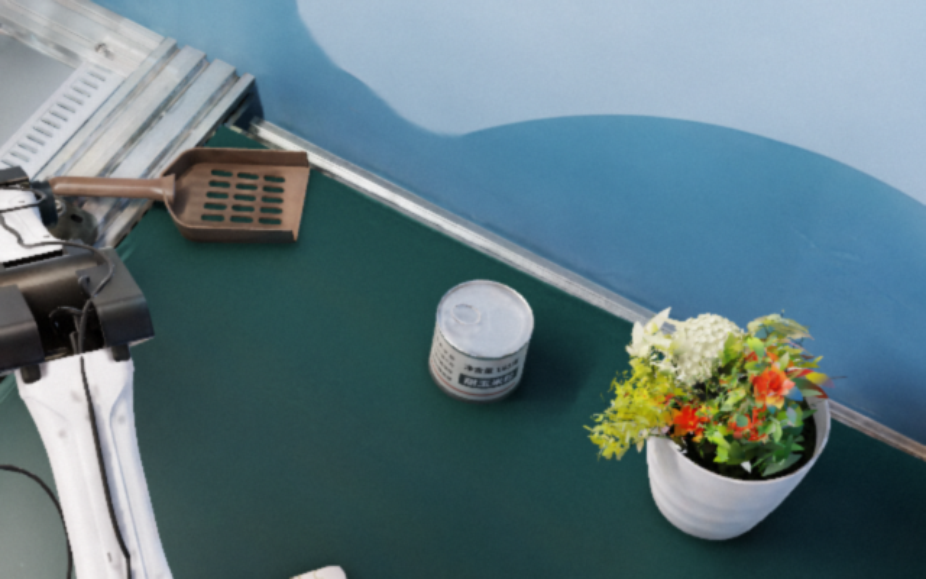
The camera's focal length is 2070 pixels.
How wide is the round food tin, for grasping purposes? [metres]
Approximately 0.07m
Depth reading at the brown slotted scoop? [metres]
Approximately 1.71m
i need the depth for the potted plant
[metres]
Approximately 1.44m
